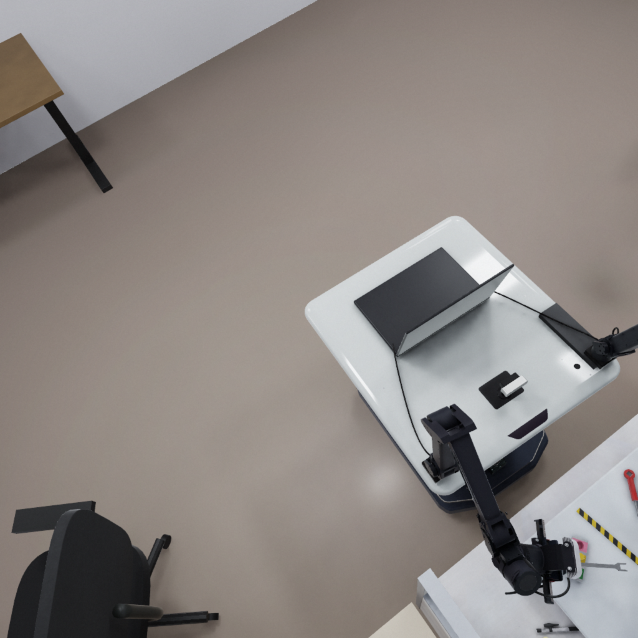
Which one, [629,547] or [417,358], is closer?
[629,547]

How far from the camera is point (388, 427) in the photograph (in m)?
1.630

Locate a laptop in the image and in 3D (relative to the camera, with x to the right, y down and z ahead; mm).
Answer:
[437, 276], at (408, -148, 1840)

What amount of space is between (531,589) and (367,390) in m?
0.746

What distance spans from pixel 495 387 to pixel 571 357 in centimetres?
25.4

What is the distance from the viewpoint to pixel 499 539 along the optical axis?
3.668ft

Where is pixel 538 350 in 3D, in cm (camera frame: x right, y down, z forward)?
(68.6, 9.9, 166.8)

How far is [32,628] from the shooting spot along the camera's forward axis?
5.711 ft

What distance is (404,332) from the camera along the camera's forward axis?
5.749 ft

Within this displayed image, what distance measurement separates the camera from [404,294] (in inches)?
71.85

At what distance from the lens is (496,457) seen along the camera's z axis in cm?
153.3

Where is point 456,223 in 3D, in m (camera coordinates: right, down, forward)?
(0.507, -0.350, 1.964)

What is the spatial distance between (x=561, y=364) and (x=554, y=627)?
717 mm

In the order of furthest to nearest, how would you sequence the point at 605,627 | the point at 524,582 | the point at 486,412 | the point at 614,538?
the point at 486,412, the point at 614,538, the point at 605,627, the point at 524,582

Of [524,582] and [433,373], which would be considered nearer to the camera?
[524,582]

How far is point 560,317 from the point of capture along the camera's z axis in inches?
66.56

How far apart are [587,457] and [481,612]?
0.518 m

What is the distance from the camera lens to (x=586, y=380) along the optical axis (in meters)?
1.596
